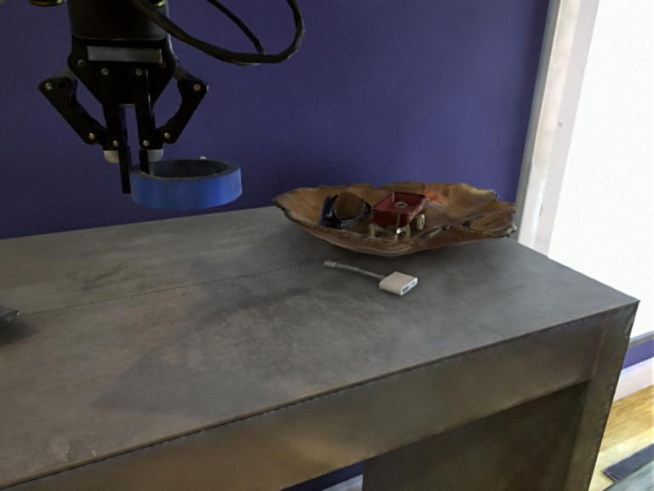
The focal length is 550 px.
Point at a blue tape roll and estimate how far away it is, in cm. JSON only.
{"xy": [197, 185], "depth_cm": 44.6}
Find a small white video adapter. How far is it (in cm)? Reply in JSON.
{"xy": [401, 282], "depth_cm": 58.5}
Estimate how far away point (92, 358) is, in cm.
45.6
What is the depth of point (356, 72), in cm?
87.0
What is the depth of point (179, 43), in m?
0.730
